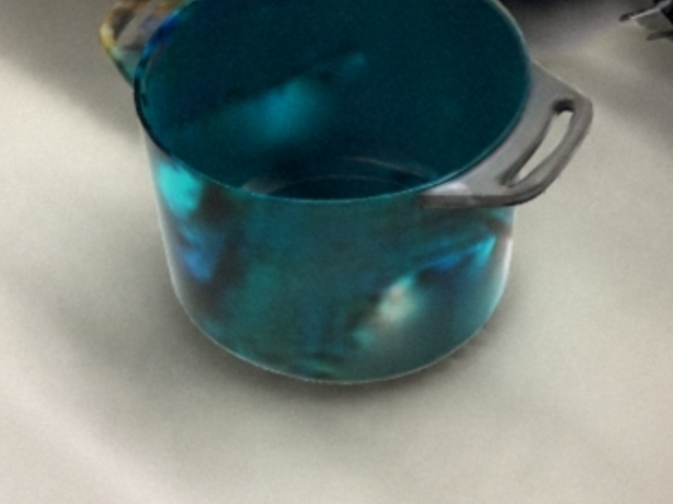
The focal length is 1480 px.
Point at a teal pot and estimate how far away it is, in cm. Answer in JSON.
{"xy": [289, 173], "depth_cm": 50.9}
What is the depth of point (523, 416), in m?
0.431
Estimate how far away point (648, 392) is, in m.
0.432
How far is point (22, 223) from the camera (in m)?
0.513
